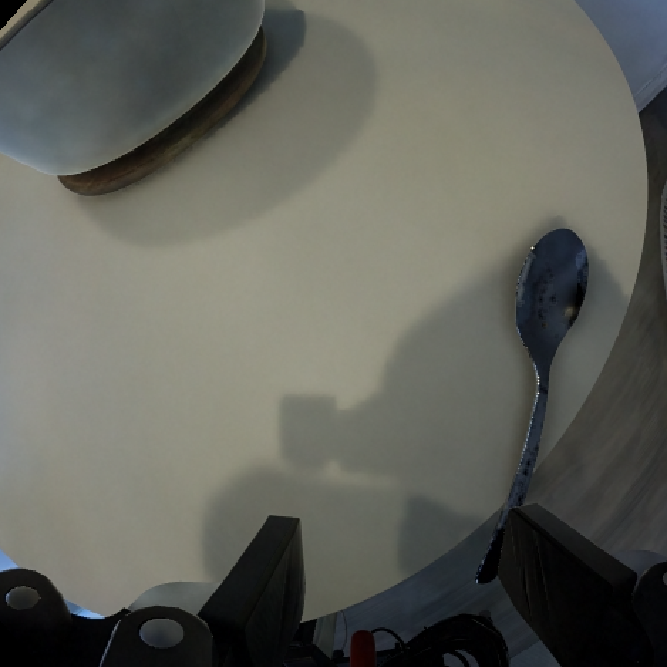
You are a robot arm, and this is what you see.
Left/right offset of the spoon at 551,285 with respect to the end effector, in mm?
Right by 78 millimetres.
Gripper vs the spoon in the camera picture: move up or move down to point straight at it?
Up.
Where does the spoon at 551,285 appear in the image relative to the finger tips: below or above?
Above.
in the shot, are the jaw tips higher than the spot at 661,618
Yes.
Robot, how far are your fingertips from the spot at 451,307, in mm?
~102 millimetres.
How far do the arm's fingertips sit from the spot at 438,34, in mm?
~279 millimetres.
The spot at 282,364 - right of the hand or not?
No.
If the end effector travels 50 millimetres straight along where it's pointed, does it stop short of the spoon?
Yes.
